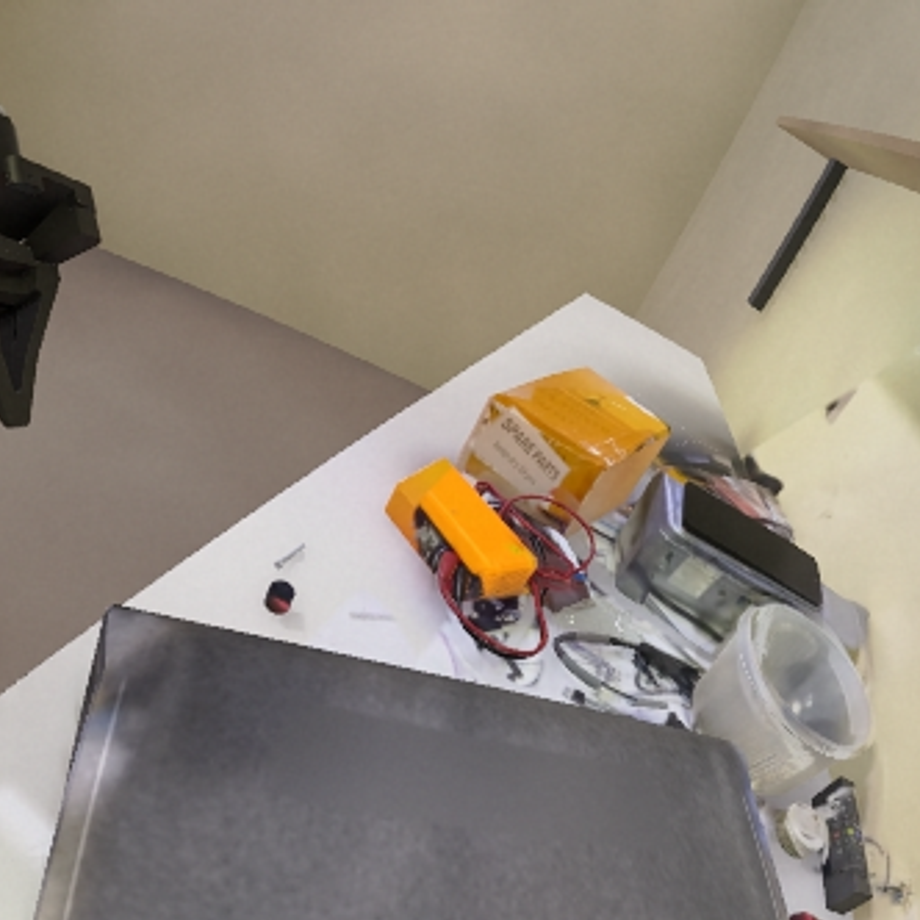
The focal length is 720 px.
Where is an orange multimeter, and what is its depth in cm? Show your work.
Pixel: (464, 522)
Opposite edges: (405, 477), (508, 592)
Size in the image = sqrt((508 - 405)**2 + (592 - 477)**2) = 154 px
True size ~ 12.2 cm
Distance from the camera = focal length * true size / size in the image = 720 * 12.2 / 154 = 57.0 cm
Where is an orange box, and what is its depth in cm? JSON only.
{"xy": [522, 447], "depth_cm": 62.2}
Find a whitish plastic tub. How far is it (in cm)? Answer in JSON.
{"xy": [807, 691], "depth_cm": 55.3}
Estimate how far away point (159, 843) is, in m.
0.235
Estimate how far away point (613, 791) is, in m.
0.328
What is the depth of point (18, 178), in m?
0.239
